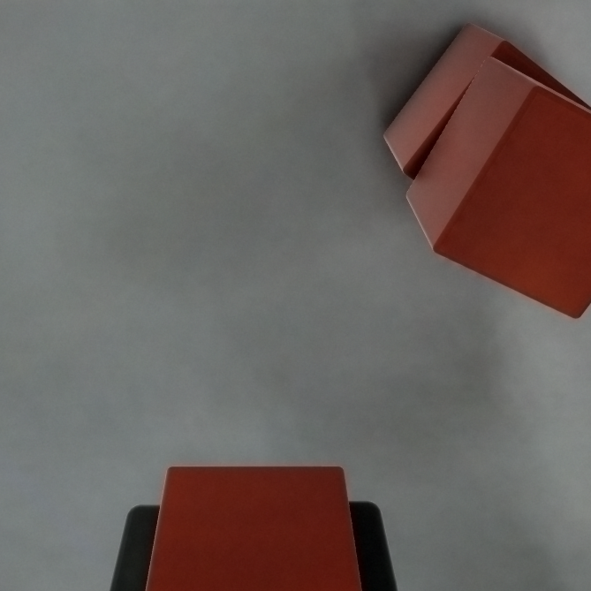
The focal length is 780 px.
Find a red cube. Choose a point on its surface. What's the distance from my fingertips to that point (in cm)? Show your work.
Where the fingertips would meet: pixel (255, 552), depth ≈ 11.6 cm
Red cube: pixel (538, 178), depth ≈ 10.5 cm
Ahead = object depth - fingertip depth = 10.5 - 11.6 = -1.1 cm
Right of the fingertips ≈ 3.8 cm
Down from the fingertips ≈ -5.3 cm
Distance = sqrt(ahead^2 + right^2 + down^2) = sqrt((-1.1)^2 + 3.8^2 + (-5.3)^2) = 6.6 cm
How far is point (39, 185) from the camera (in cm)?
15.9
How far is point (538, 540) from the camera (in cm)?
20.4
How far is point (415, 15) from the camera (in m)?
0.143
